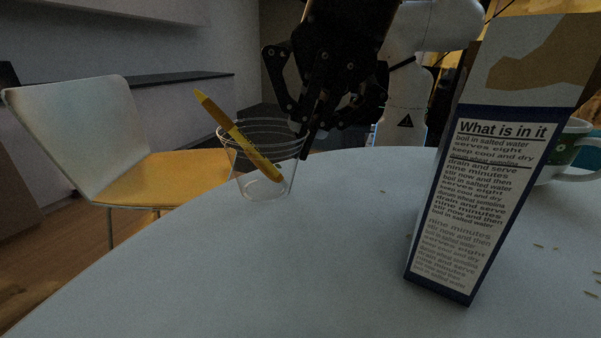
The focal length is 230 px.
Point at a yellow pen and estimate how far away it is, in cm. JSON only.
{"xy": [213, 111], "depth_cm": 22.7}
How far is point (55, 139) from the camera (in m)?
0.638
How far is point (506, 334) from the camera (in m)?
0.138
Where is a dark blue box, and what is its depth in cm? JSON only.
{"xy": [546, 51], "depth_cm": 9.0}
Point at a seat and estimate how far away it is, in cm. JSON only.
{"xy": [61, 122], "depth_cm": 68.5}
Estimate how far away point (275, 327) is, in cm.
13.7
